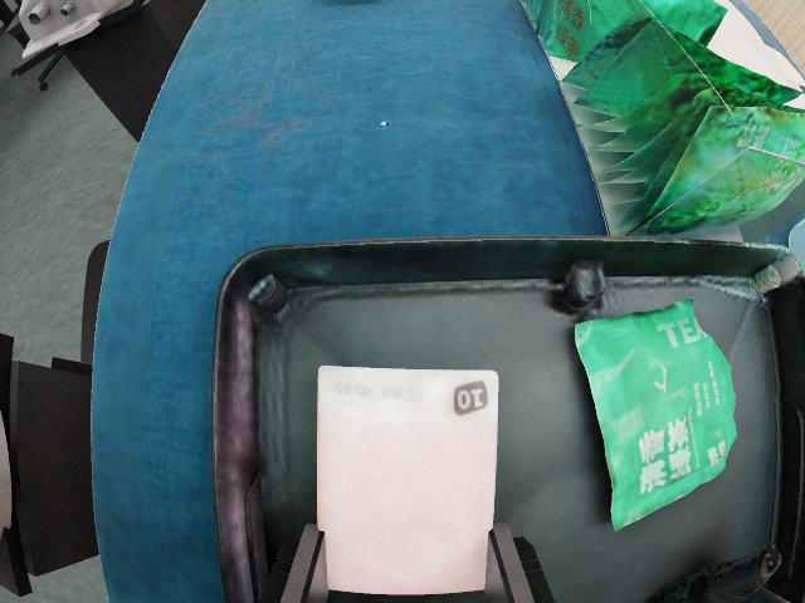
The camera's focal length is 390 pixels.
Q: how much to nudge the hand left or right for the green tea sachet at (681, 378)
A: Right by 0.120 metres
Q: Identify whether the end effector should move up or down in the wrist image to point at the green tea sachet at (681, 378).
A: Up
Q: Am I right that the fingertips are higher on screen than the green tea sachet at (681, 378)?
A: No
